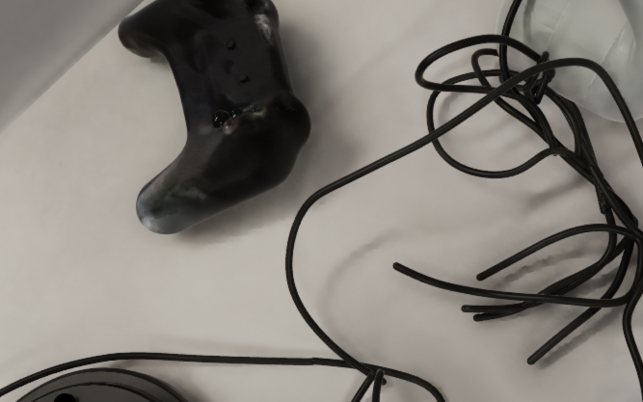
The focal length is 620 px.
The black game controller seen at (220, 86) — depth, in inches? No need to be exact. 14 inches
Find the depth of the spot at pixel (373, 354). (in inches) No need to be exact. 13 inches
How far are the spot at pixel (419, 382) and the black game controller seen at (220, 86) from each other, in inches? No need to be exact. 8 inches
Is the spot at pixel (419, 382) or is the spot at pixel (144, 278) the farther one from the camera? the spot at pixel (144, 278)
